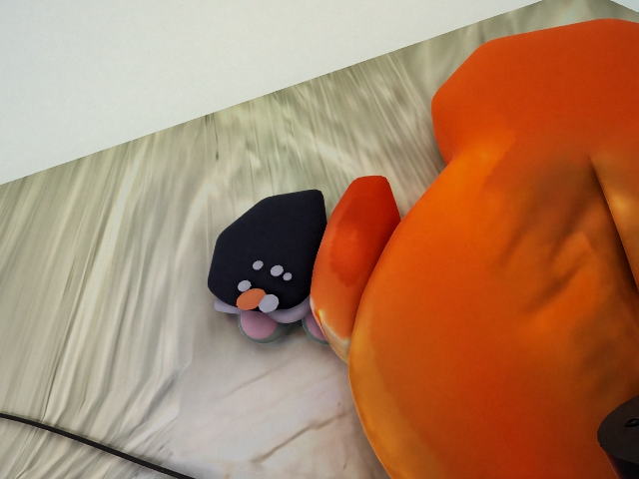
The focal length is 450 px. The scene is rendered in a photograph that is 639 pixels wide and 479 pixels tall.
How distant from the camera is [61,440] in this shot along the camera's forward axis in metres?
0.37

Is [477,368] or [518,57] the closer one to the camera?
[477,368]

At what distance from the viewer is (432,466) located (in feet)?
0.86

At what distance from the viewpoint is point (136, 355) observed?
40.9 cm

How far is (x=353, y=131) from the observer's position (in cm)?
55.7

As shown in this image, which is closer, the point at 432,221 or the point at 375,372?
the point at 375,372

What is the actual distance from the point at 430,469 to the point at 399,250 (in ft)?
0.48

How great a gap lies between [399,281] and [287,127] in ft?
1.11

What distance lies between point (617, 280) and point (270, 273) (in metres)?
0.25

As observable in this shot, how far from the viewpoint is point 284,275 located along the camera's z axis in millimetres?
373

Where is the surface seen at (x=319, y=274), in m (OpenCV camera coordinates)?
(0.000, 0.028, 0.358)

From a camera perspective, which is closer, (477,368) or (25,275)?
(477,368)

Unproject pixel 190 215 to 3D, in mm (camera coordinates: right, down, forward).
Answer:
(-149, -28, 516)

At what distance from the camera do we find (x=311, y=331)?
0.37 m

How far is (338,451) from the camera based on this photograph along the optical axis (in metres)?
0.33

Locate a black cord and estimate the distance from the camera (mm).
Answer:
[169, 471], 328 mm

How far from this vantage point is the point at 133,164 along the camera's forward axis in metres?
0.60

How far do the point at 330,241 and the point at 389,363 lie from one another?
11.7cm
